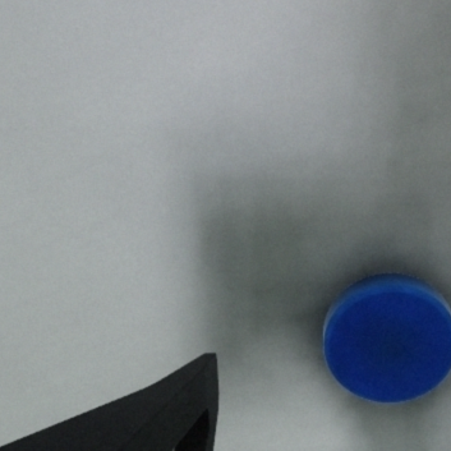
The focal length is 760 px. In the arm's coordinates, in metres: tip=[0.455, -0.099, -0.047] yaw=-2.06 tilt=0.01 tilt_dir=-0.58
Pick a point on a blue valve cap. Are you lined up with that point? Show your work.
Blue valve cap: at (392, 313)
Where the gripper would land: (343, 332)
Gap right in the picture ≈ 0.014 m
Gap up in the picture ≈ 0.006 m
Picture right, in the arm's axes = (cos(yaw), sin(yaw)) = (cos(-2.06), sin(-2.06)) = (-0.470, -0.883)
Picture up, in the arm's axes = (-sin(yaw), cos(yaw)) = (0.883, -0.470)
Move = gap right × picture right + gap up × picture up = 0.014 × (-0.470, -0.883) + 0.006 × (0.883, -0.470) = (-0.001, -0.015) m
New position = tip + move = (0.455, -0.099) + (-0.001, -0.015) = (0.454, -0.114) m
Distance to move = √((-0.001)² + (-0.015)²) = 0.015 m
Lined up (within 0.02 m)? 0.015 < 0.02, so yes
